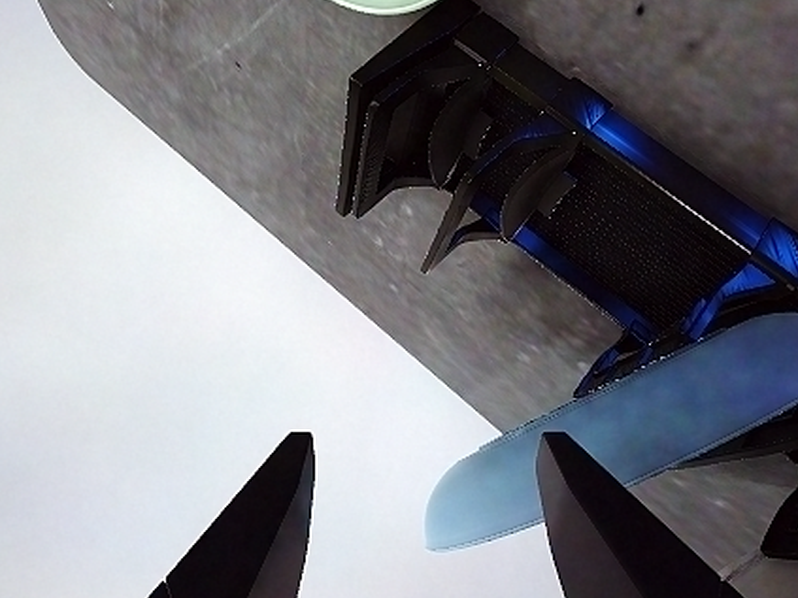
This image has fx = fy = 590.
Question: how far forward along the gripper's pointing direction is the blue plate at <738, 359> relative to the finger tips
(in centimeters)
Answer: 6.7 centimetres.

Question: how far forward along the gripper's pointing direction is the surface at <653, 385> relative to the finger tips
(in centimeters)
Answer: 6.4 centimetres.

Question: how far forward along the gripper's pointing direction is the surface at <391, 140> relative to the finger tips
(in centimeters)
Answer: 25.1 centimetres.

Question: Is the blue plate at <738, 359> within 5 centimetres of the gripper's line of approach?
Answer: No.

Question: Would the gripper have to move left or right to meet the surface at <653, 385>?
Answer: Right.

